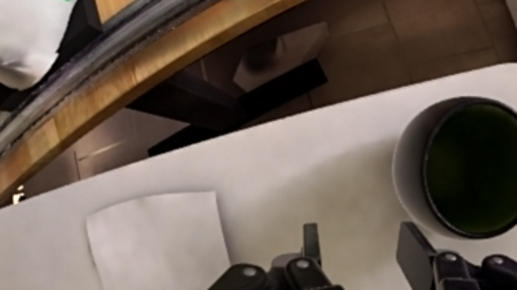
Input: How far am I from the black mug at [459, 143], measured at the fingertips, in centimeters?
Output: About 17.9 centimeters
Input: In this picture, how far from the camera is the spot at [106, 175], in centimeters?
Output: About 35.2 centimeters
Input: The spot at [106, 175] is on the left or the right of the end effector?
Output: Left
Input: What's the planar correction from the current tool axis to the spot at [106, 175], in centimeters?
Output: Left: 24.0 centimeters, down: 1.8 centimeters
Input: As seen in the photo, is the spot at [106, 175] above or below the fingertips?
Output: Above
